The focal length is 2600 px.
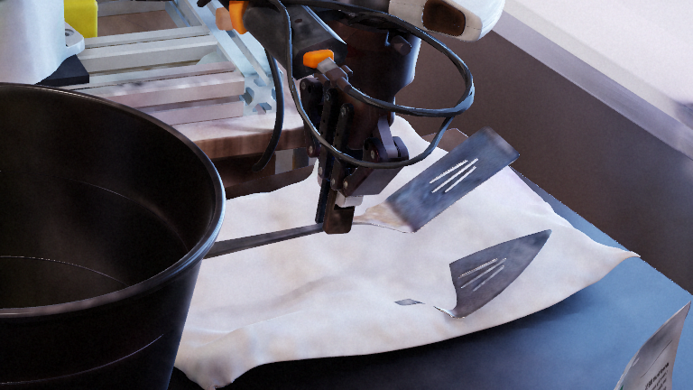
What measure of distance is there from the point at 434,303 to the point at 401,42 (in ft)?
0.738

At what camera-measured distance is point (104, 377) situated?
148.5 centimetres

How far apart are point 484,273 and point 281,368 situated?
186 mm

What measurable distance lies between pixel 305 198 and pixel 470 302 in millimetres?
188

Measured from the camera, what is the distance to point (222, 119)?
88.71 inches

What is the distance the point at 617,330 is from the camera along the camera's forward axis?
196.5cm

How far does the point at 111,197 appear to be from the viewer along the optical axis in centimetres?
165.7

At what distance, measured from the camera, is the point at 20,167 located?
1670 millimetres

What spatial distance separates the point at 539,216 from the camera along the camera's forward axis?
2045mm

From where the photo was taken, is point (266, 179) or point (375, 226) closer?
point (375, 226)

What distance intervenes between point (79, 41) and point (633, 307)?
560 mm

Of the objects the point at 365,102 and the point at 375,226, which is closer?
the point at 365,102

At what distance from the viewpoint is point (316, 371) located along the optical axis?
188.9cm

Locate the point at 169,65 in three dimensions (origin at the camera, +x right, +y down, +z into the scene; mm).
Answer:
(-157, -115, 2305)

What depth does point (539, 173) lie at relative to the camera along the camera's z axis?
10.274ft

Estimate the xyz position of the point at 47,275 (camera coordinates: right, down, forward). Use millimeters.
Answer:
(-194, 52, 1691)

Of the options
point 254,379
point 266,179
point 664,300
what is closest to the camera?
point 254,379

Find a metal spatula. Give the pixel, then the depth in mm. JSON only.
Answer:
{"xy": [409, 202], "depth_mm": 1954}
